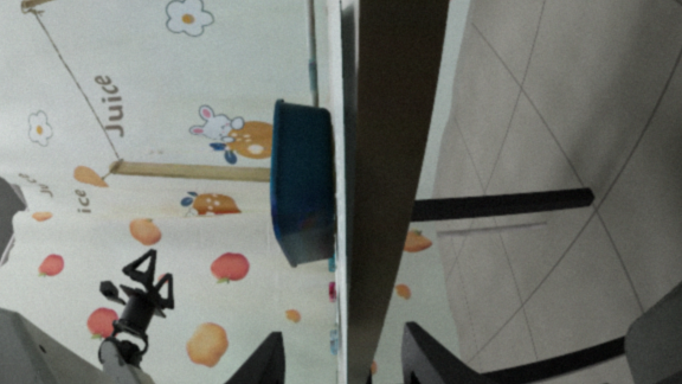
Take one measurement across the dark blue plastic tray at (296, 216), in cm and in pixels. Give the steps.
Actual size ≈ 6.6 cm
Edges: (269, 183), (335, 183)
Size in pixels = 335 - 269 = 66 px
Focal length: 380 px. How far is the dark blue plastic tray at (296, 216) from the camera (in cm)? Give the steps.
Depth = focal length * actual size / size in pixels = 380 * 6.6 / 66 = 38.0 cm
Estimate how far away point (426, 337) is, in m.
0.087
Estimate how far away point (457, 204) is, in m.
0.896
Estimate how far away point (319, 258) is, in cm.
51.6
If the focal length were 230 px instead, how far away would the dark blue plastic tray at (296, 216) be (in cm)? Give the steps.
Depth = focal length * actual size / size in pixels = 230 * 6.6 / 66 = 23.0 cm
